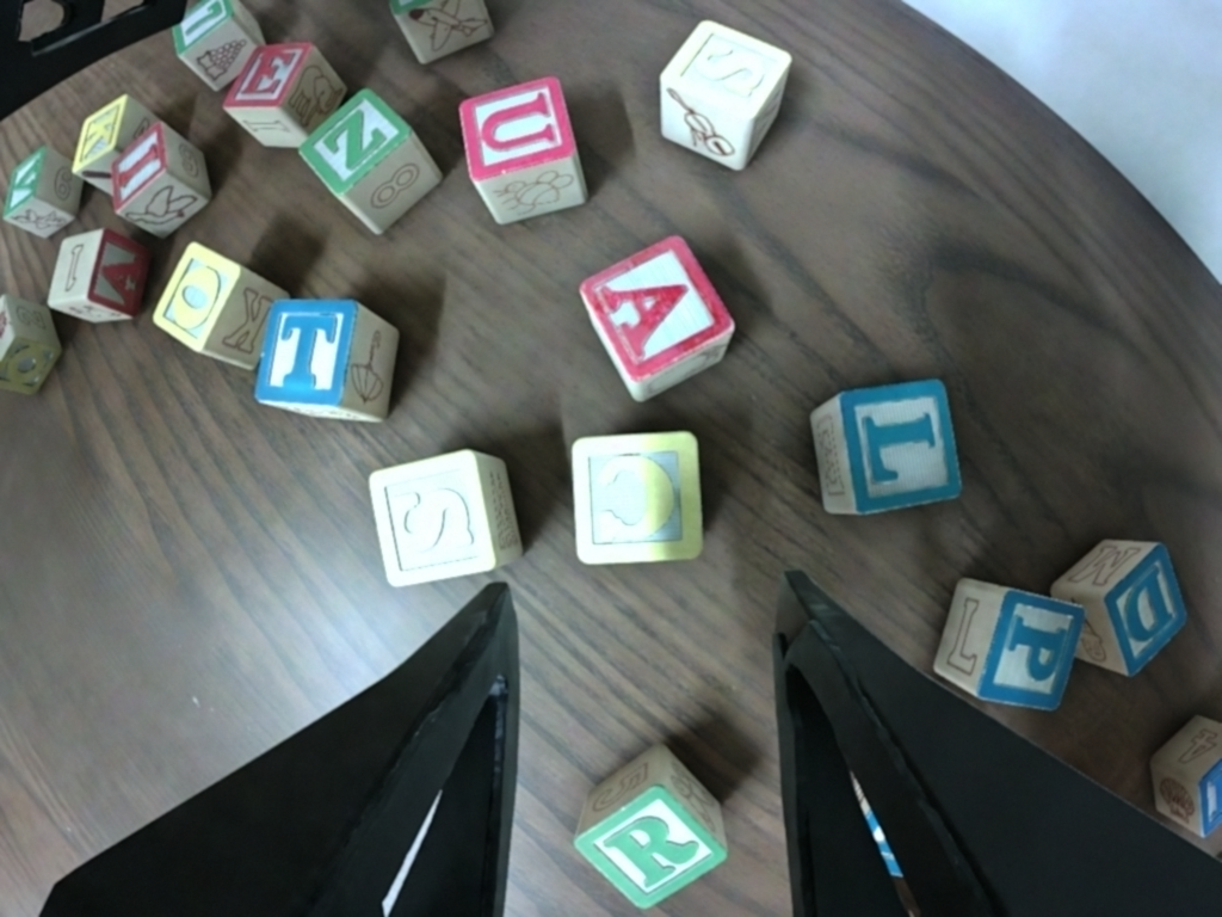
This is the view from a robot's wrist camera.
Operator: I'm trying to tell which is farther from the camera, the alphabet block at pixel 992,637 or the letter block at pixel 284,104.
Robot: The letter block.
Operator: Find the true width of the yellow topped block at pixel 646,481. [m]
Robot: Approx. 0.030 metres.
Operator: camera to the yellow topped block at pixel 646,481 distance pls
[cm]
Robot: Approx. 14.6 centimetres.
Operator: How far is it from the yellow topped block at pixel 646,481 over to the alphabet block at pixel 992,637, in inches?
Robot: Approx. 3.9 inches.
